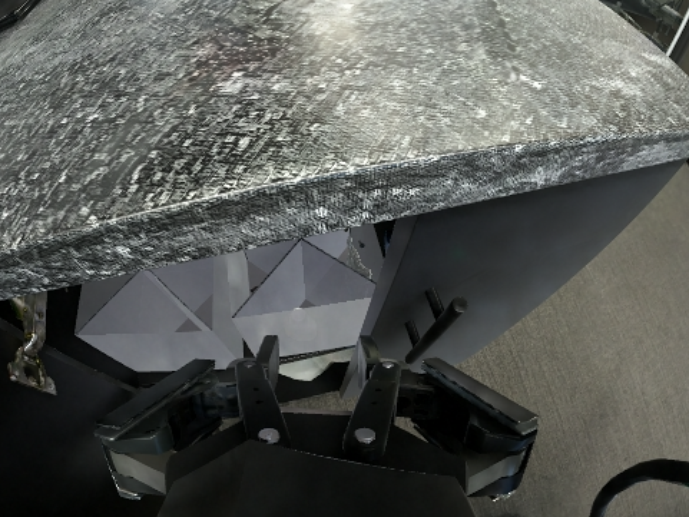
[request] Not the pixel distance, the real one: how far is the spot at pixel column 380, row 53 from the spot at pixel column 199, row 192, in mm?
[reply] 110mm
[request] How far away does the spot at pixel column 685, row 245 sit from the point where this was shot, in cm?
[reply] 121.4cm
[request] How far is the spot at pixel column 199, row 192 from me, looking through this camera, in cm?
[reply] 11.2cm
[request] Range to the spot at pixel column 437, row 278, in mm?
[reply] 271mm
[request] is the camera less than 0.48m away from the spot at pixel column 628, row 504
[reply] no
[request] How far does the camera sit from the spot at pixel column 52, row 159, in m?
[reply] 0.117m
